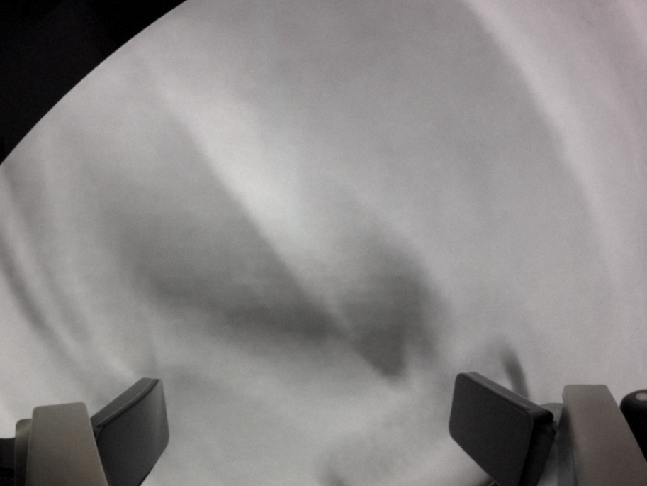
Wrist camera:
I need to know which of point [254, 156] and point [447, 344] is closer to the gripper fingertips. Point [447, 344].
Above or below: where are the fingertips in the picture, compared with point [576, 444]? Above.
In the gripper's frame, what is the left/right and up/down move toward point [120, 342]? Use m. 0.068 meters left / 0.013 meters up.
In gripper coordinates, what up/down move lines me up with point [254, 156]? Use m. 0.077 meters up.
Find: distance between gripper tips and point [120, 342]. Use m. 0.070 meters.
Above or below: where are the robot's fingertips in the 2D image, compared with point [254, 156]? Below.
